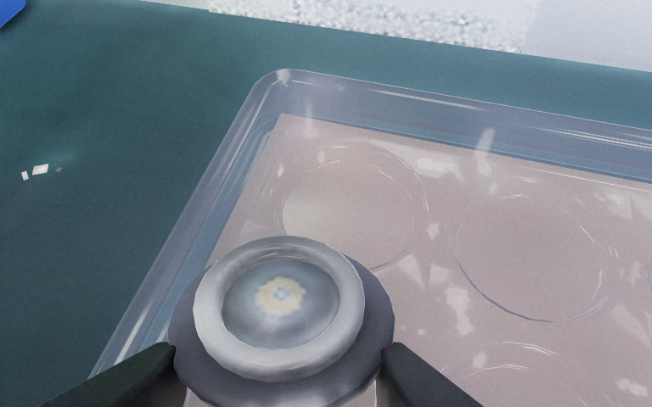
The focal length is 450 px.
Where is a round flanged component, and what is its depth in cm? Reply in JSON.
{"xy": [250, 326], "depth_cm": 7.5}
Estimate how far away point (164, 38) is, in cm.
21.6
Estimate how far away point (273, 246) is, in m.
0.087
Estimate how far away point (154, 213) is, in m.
0.156
